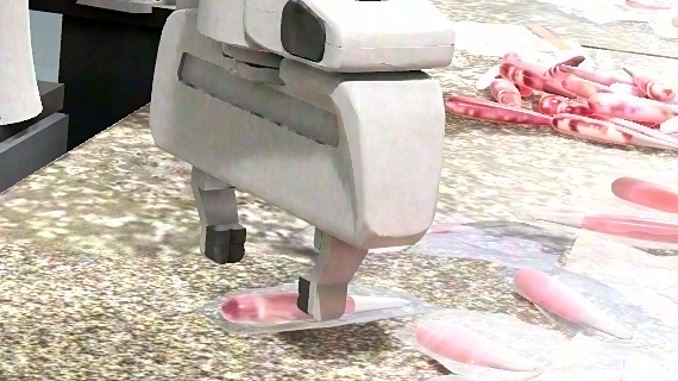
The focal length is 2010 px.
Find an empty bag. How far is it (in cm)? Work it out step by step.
Pixel: (504, 249)
Edge pixels: (430, 232), (564, 252)
Size in the image = sqrt((564 - 430)^2 + (252 - 232)^2) = 135 px
Real size ≈ 7.6 cm
Depth = focal length * real size / size in the image = 2010 * 7.6 / 135 = 113.2 cm
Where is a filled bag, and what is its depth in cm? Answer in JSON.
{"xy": [616, 223], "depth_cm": 115.2}
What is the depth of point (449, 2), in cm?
200.8
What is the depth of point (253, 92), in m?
0.935
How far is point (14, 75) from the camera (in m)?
1.297
